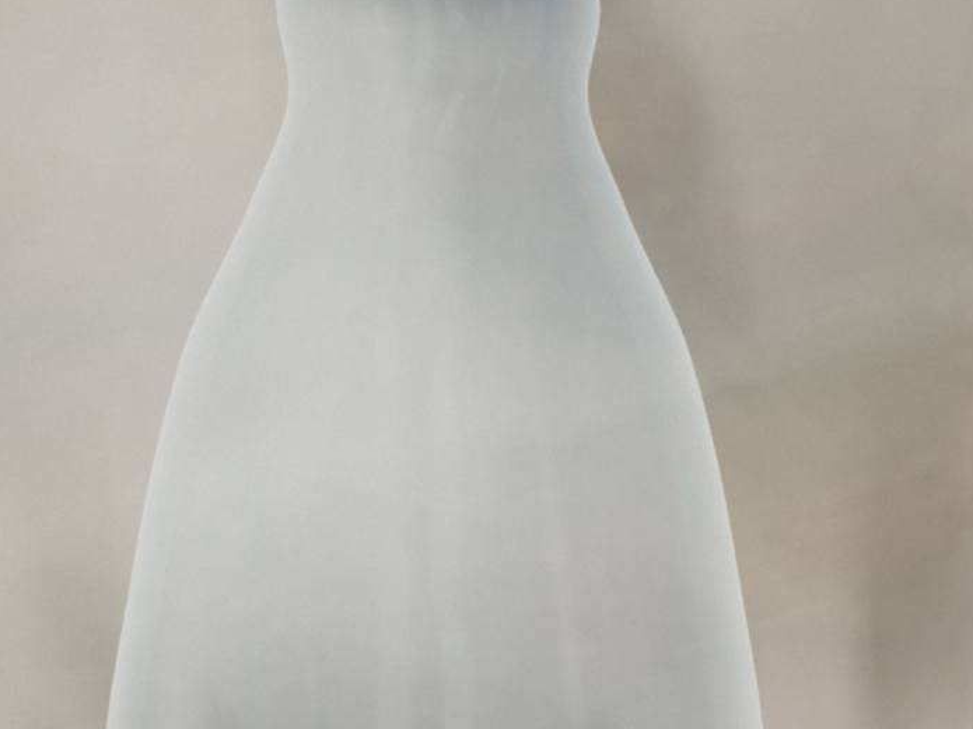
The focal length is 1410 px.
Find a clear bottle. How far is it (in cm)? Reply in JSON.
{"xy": [517, 563], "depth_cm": 10.9}
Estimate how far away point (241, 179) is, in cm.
16.1
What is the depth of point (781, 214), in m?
0.163
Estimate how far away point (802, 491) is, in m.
0.169
